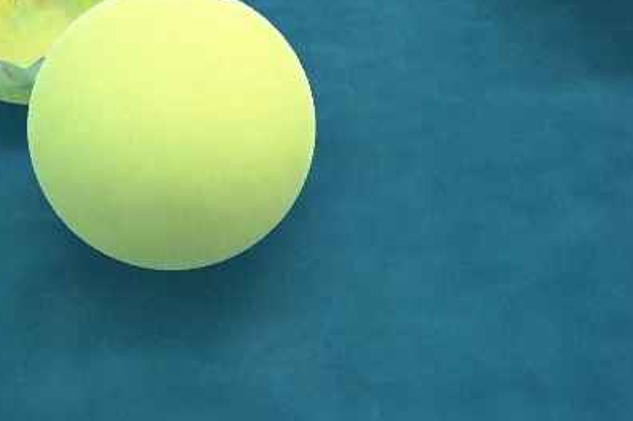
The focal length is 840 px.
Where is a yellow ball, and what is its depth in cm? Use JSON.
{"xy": [194, 78], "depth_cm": 12.7}
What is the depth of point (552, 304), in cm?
15.3
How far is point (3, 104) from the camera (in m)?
0.196
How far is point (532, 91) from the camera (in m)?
0.198
